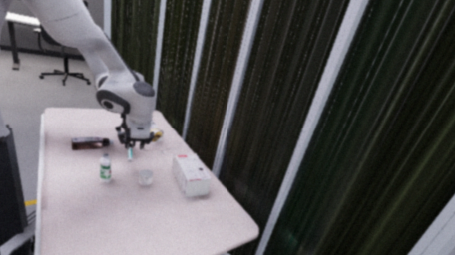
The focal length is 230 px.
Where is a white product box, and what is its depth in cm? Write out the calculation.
Pixel: (194, 179)
Endpoints: (176, 181), (204, 168)
Size in the image = √((204 − 176)² + (181 − 168)²) = 31 px
True size ≈ 13.2 cm
Distance from the camera = focal length × true size ÷ size in the image = 230 × 13.2 ÷ 31 = 97.9 cm
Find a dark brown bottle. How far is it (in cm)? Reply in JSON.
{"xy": [90, 144], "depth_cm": 101.5}
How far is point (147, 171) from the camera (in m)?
0.920
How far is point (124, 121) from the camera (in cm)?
101.2
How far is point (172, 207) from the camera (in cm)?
84.5
